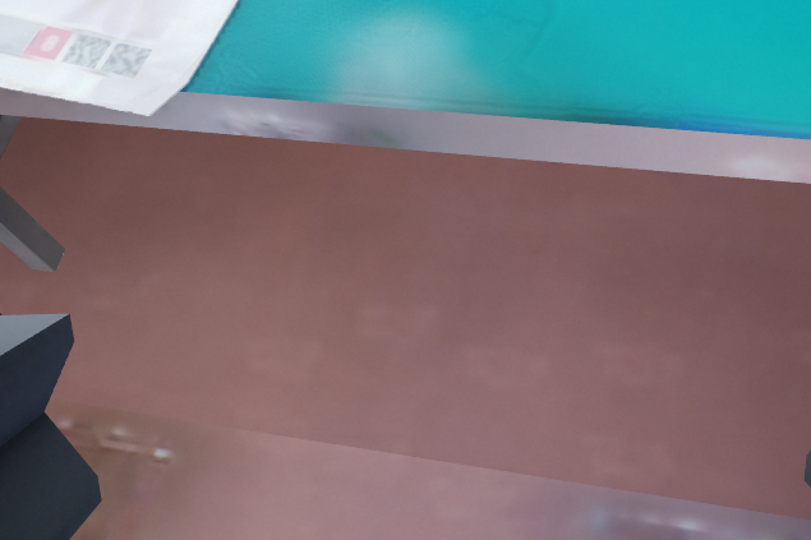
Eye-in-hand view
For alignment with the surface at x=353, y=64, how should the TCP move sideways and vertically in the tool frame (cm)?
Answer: left 3.5 centimetres; up 3.9 centimetres
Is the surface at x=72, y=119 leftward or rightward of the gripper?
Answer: left
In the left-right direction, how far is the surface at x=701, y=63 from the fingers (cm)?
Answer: right 8.8 centimetres
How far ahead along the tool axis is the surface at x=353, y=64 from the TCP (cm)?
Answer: 23.9 centimetres
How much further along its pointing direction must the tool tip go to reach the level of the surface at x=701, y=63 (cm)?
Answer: 21.4 centimetres
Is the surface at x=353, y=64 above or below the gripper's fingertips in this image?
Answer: above
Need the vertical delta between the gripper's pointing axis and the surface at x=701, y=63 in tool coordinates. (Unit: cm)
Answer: up 3.9 centimetres
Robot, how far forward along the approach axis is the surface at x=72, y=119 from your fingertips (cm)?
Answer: 27.7 centimetres
